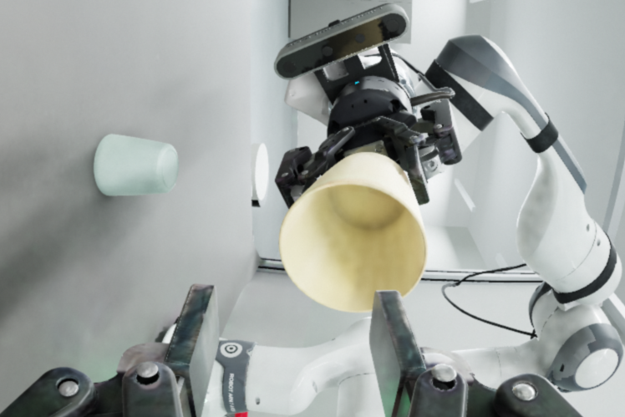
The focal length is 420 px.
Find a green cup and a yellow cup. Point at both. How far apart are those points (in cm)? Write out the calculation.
Green cup: at (152, 167), depth ≈ 44.5 cm
Yellow cup: at (377, 245), depth ≈ 26.6 cm
Difference in the image plane ≈ 21.6 cm
Depth difference = 44.5 - 26.6 = 17.9 cm
Total distance = √(difference in the image plane² + depth difference²) = √(21.6² + 17.9²) = 28.1 cm
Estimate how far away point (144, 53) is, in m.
0.547
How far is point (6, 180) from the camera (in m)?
0.307
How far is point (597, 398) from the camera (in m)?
0.716
